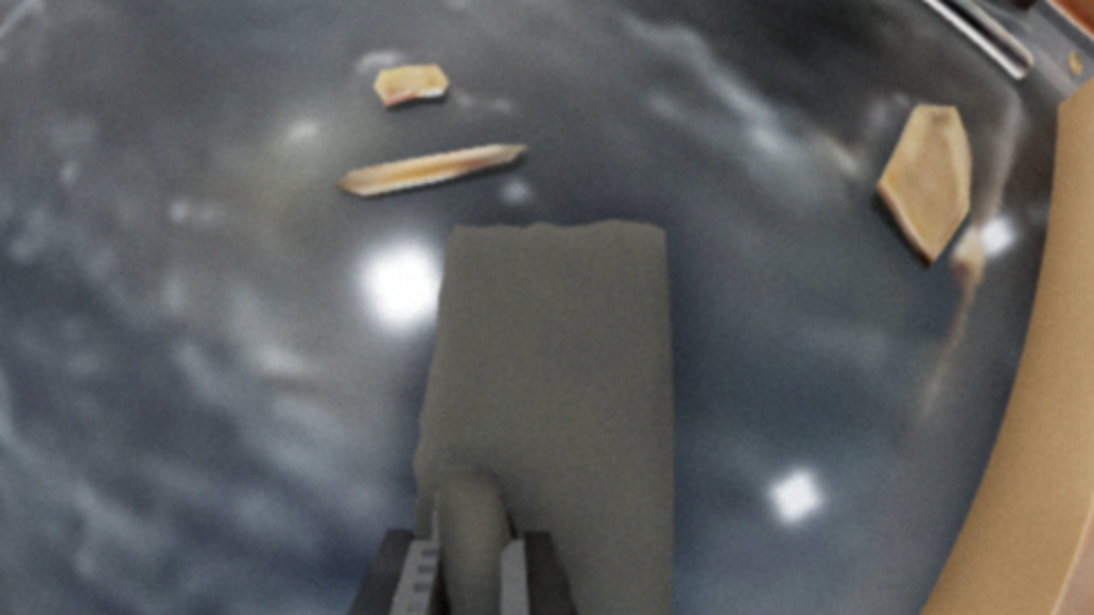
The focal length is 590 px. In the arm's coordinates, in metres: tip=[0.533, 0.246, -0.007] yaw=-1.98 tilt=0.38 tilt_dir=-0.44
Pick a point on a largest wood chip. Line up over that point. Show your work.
Largest wood chip: at (930, 179)
Spot straight below the gripper: (474, 551)
Gap right in the picture: about 0.100 m
Gap up in the picture: about 0.068 m
Picture right, in the arm's axes = (cos(yaw), sin(yaw)) = (cos(-1.98), sin(-1.98)) = (-0.398, -0.917)
Picture up, in the arm's axes = (-sin(yaw), cos(yaw)) = (0.917, -0.398)
Move = gap right * picture right + gap up * picture up = 0.100 * (-0.398, -0.917) + 0.068 * (0.917, -0.398) = (0.023, -0.119) m
Target = tip + move = (0.533, 0.246) + (0.023, -0.119) = (0.556, 0.127) m
Distance to move = sqrt(0.023^2 + (-0.119)^2) = 0.121 m
Lined up before the move (within 0.02 m)? 0.121 >= 0.02, so no
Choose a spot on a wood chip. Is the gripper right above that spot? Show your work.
Wood chip: at (430, 84)
Spot straight below the gripper: (474, 551)
Gap right in the picture: about -0.010 m
Gap up in the picture: about 0.087 m
Picture right, in the arm's axes = (cos(yaw), sin(yaw)) = (cos(-1.98), sin(-1.98)) = (-0.398, -0.917)
Picture up, in the arm's axes = (-sin(yaw), cos(yaw)) = (0.917, -0.398)
Move = gap right * picture right + gap up * picture up = -0.010 * (-0.398, -0.917) + 0.087 * (0.917, -0.398) = (0.084, -0.025) m
Target = tip + move = (0.533, 0.246) + (0.084, -0.025) = (0.617, 0.221) m
Distance to move = sqrt(0.084^2 + (-0.025)^2) = 0.088 m
Lined up (within 0.02 m)? 0.088 >= 0.02, so no
